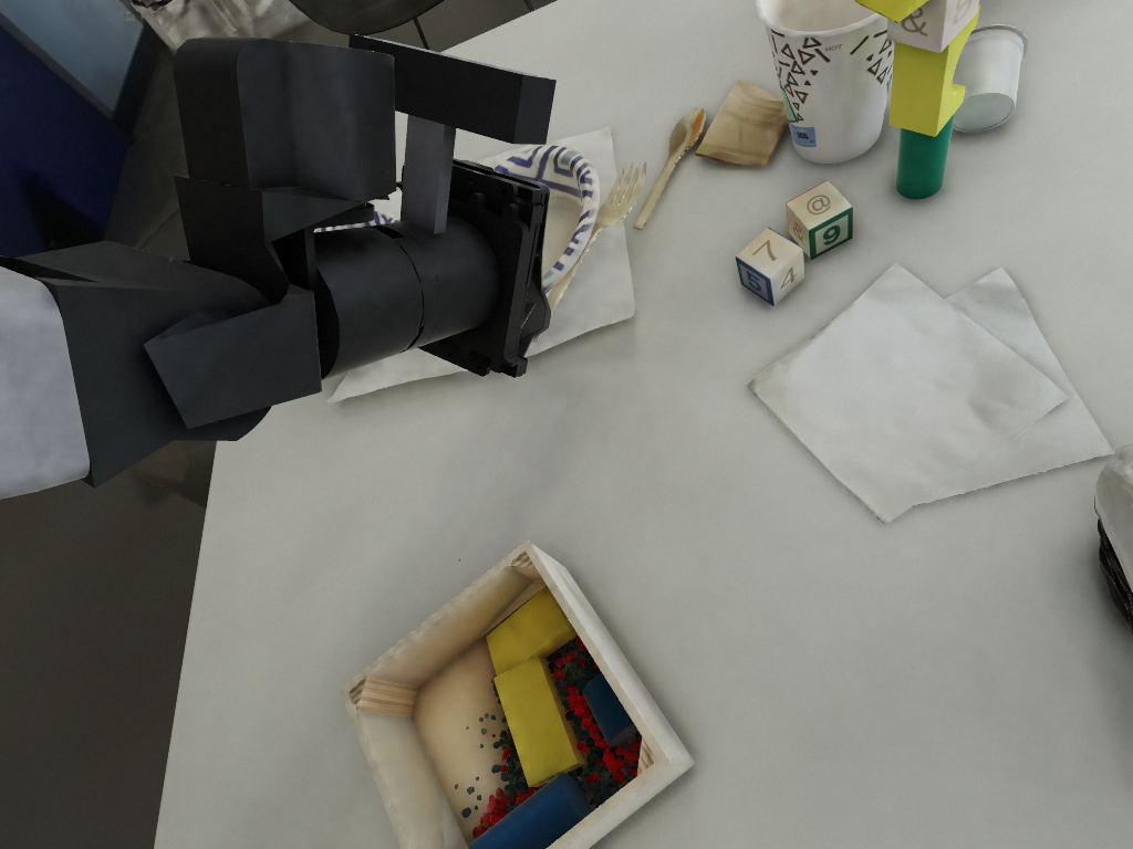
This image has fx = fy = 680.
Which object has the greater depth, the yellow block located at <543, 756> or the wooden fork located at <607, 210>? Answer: the wooden fork
